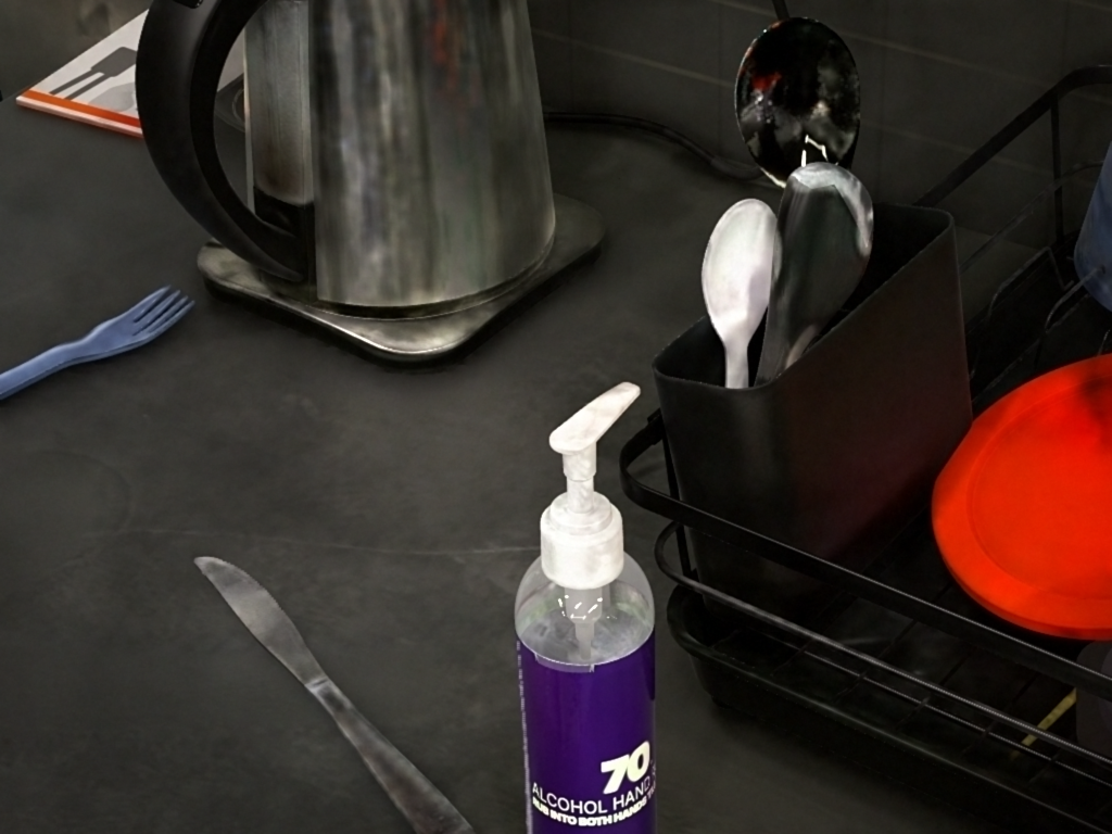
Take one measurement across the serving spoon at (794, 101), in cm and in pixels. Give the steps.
Real size ≈ 5.0 cm
Endpoints: (736, 118), (858, 83)
Size in the image = √((858 - 736)² + (118 - 83)²) = 127 px
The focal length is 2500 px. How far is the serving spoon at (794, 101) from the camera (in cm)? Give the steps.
Depth = focal length · real size / size in the image = 2500 · 5.0 / 127 = 98.4 cm
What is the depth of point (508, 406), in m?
1.180
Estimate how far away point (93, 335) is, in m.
1.231
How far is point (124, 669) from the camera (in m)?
1.036
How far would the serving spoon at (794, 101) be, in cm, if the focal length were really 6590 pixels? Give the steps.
Depth = focal length · real size / size in the image = 6590 · 5.0 / 127 = 259.4 cm
